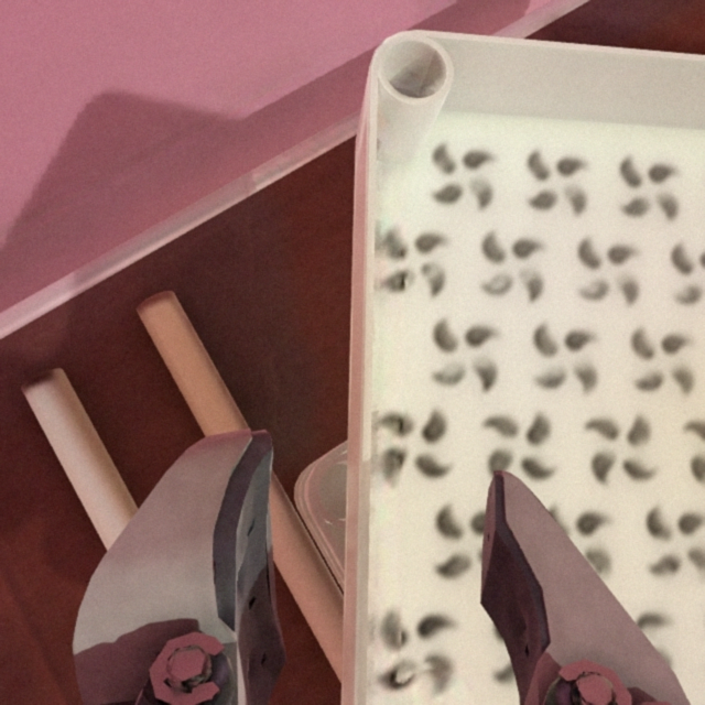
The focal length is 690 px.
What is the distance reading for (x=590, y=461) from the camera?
0.572 ft

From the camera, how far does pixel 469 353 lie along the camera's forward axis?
176mm

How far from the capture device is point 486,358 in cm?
17.6

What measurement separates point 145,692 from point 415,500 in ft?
0.32

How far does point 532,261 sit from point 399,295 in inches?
1.48

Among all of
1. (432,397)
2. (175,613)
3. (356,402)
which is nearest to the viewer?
(175,613)

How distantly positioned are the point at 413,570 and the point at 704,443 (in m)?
0.08

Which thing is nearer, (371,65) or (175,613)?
(175,613)

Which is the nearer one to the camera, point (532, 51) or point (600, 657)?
point (600, 657)

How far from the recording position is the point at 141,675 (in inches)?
3.46

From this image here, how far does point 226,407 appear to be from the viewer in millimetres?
254

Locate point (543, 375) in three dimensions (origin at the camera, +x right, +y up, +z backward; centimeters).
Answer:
(4.9, -0.6, -17.7)

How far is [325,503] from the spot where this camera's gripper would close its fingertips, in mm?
57

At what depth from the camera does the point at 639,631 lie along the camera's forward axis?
99 mm

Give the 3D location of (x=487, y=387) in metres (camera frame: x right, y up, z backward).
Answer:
(0.034, -0.009, -0.175)

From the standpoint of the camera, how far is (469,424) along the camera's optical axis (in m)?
0.17

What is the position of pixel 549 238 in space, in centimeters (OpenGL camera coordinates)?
(5.3, 3.0, -18.6)

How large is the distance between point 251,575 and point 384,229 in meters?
0.10

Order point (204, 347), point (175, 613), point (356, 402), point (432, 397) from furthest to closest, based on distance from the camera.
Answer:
point (204, 347) → point (432, 397) → point (356, 402) → point (175, 613)

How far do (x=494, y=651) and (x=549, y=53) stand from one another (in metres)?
0.14

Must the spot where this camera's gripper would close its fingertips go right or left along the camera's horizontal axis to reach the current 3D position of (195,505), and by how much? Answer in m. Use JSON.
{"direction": "left", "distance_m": 0.026}

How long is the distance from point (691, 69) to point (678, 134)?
1.11 inches

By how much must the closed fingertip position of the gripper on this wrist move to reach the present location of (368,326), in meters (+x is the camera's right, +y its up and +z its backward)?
(-0.002, 0.029, -0.010)

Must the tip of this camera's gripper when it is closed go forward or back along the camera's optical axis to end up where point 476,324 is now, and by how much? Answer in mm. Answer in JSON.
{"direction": "forward", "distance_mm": 44}

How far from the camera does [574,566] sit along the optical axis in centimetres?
10.6

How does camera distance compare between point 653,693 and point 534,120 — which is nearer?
point 653,693

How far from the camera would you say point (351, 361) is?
169 mm
